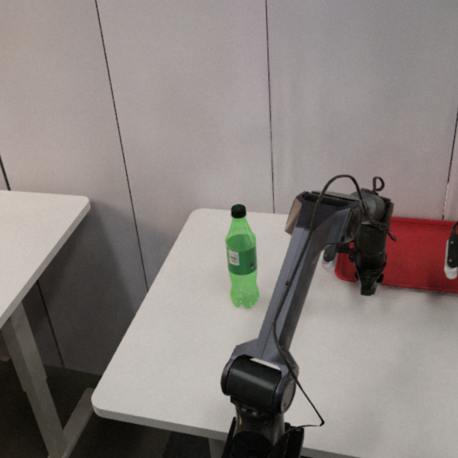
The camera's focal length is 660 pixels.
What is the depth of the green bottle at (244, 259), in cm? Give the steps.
Actual span: about 5.9 cm
Edge pixels: (227, 261), (256, 259)
Span in pixels = sqrt((256 - 227)^2 + (261 - 259)^2) = 29 px
Depth = focal length * actual span / span in pixels = 660 * 5.9 / 29 = 134.3 cm
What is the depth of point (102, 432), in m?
2.141
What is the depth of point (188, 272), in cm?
153.6
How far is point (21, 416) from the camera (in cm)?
223.5
